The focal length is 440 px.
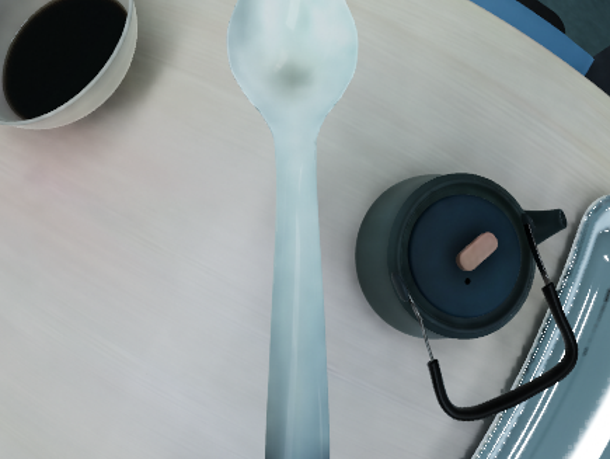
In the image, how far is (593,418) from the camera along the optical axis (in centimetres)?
24.9

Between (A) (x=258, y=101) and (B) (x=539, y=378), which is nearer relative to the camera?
(A) (x=258, y=101)

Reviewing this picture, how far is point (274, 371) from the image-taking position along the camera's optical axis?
0.245 feet

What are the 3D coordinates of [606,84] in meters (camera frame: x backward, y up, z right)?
(-0.451, 0.192, 0.390)

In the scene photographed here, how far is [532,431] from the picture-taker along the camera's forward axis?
247 millimetres

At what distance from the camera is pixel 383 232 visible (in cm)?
21.0

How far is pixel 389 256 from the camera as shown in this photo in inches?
7.81

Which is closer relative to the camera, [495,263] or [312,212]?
[312,212]

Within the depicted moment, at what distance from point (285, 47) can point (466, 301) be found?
14.8 cm

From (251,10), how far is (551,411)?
0.296m

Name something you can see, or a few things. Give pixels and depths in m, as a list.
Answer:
- dark teapot [387, 261]: 0.199 m

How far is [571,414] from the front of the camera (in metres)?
0.248

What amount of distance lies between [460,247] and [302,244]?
0.141 meters

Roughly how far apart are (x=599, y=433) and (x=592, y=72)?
19.74 inches

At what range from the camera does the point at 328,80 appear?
0.099 m

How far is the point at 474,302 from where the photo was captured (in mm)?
198

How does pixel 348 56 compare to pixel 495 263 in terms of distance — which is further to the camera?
pixel 495 263

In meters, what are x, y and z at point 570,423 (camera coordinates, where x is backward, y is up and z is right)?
(-0.248, -0.131, 0.191)
